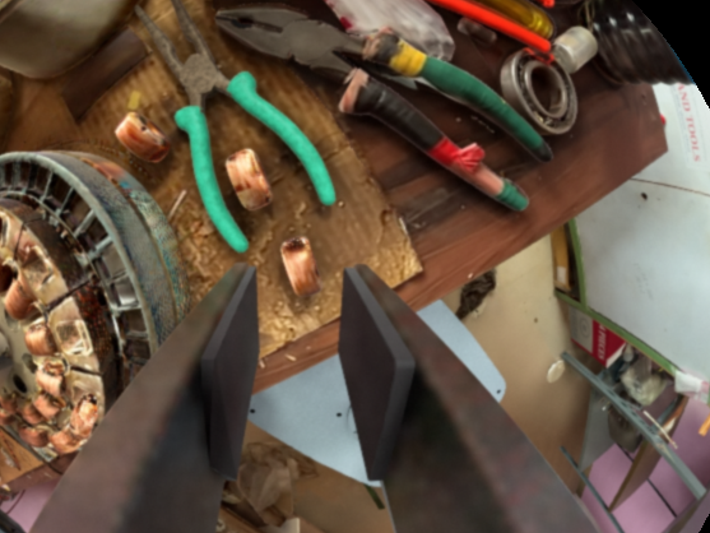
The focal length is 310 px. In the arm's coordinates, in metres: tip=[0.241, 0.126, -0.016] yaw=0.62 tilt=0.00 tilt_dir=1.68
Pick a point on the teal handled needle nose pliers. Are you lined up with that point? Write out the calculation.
Teal handled needle nose pliers: pixel (193, 74)
Spot straight below the gripper: (299, 271)
Offset right in the picture ≈ -0.053 m
Offset up in the picture ≈ 0.096 m
Picture right, in the arm's axes = (cos(yaw), sin(yaw)) = (cos(0.62), sin(0.62)) = (0.814, 0.581)
Picture up, in the arm's axes = (-sin(yaw), cos(yaw)) = (-0.581, 0.814)
Move = offset right · picture right + offset up · picture up = -0.053 · (0.814, 0.581) + 0.096 · (-0.581, 0.814) = (-0.099, 0.047) m
New position = tip + move = (0.241, 0.126) + (-0.099, 0.047) = (0.142, 0.173) m
Length of the move = √((-0.099)² + 0.047²) = 0.110 m
Lined up (within 0.02 m)? 0.110 ≥ 0.02, so no
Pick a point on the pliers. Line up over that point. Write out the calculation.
Pliers: pixel (320, 46)
Spot straight below the gripper: (299, 271)
Offset right in the picture ≈ 0.008 m
Offset up in the picture ≈ 0.109 m
Picture right, in the arm's axes = (cos(yaw), sin(yaw)) = (cos(0.62), sin(0.62)) = (0.814, 0.581)
Picture up, in the arm's axes = (-sin(yaw), cos(yaw)) = (-0.581, 0.814)
Move = offset right · picture right + offset up · picture up = 0.008 · (0.814, 0.581) + 0.109 · (-0.581, 0.814) = (-0.057, 0.093) m
New position = tip + move = (0.241, 0.126) + (-0.057, 0.093) = (0.184, 0.219) m
Length of the move = √((-0.057)² + 0.093²) = 0.109 m
Already lined up (within 0.02 m)? 0.109 ≥ 0.02, so no
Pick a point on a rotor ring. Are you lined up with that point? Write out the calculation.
Rotor ring: pixel (147, 208)
Spot straight below the gripper: (299, 271)
Offset right in the picture ≈ -0.075 m
Offset up in the picture ≈ 0.029 m
Picture right, in the arm's axes = (cos(yaw), sin(yaw)) = (cos(0.62), sin(0.62)) = (0.814, 0.581)
Picture up, in the arm's axes = (-sin(yaw), cos(yaw)) = (-0.581, 0.814)
Move = offset right · picture right + offset up · picture up = -0.075 · (0.814, 0.581) + 0.029 · (-0.581, 0.814) = (-0.078, -0.020) m
New position = tip + move = (0.241, 0.126) + (-0.078, -0.020) = (0.163, 0.106) m
Length of the move = √((-0.078)² + (-0.020)²) = 0.081 m
Lined up (within 0.02 m)? 0.081 ≥ 0.02, so no
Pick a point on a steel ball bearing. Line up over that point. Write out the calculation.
Steel ball bearing: pixel (561, 123)
Spot straight below the gripper: (299, 271)
Offset right in the picture ≈ 0.159 m
Offset up in the picture ≈ 0.101 m
Picture right, in the arm's axes = (cos(yaw), sin(yaw)) = (cos(0.62), sin(0.62)) = (0.814, 0.581)
Picture up, in the arm's axes = (-sin(yaw), cos(yaw)) = (-0.581, 0.814)
Move = offset right · picture right + offset up · picture up = 0.159 · (0.814, 0.581) + 0.101 · (-0.581, 0.814) = (0.071, 0.175) m
New position = tip + move = (0.241, 0.126) + (0.071, 0.175) = (0.312, 0.301) m
Length of the move = √(0.071² + 0.175²) = 0.189 m
Already lined up (within 0.02 m)? 0.189 ≥ 0.02, so no
